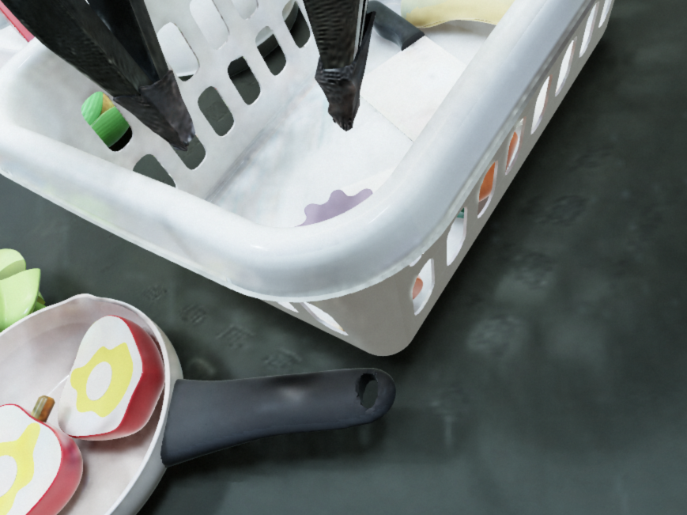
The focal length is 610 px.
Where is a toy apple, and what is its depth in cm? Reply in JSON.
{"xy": [125, 363], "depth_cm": 25.1}
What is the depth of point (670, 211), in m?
0.26
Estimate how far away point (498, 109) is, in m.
0.17
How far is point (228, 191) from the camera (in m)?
0.33
